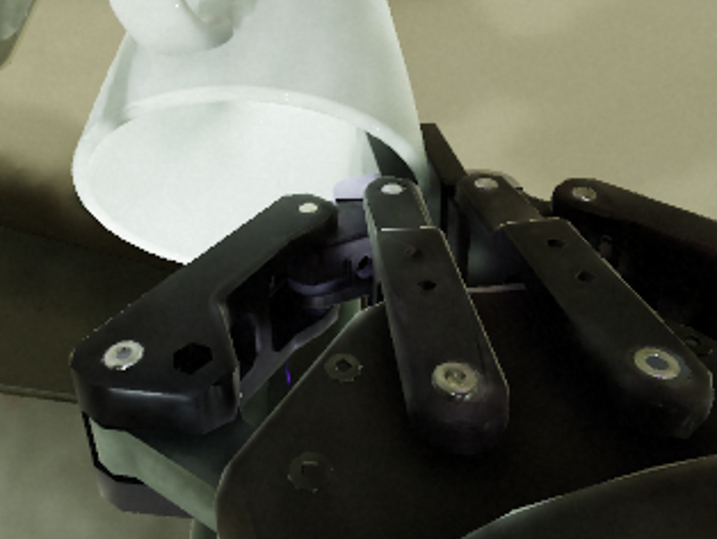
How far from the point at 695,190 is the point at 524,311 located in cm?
33.9

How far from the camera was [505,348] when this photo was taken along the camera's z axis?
0.306 ft

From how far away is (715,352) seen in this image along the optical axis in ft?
0.31

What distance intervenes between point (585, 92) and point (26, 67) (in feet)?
0.86

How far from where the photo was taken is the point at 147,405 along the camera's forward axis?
0.274 feet

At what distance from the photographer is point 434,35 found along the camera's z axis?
248 millimetres

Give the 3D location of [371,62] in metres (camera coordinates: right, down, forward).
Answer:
(0.002, -0.048, 0.132)

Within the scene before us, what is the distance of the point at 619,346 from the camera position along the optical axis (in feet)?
0.27

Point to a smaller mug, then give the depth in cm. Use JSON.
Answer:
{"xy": [266, 44], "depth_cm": 11.9}

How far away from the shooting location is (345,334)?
95 millimetres

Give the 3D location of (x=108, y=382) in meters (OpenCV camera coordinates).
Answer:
(-0.034, 0.014, 0.083)

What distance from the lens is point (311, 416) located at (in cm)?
8.2

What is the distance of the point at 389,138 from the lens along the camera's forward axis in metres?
0.13

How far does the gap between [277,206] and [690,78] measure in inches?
9.79
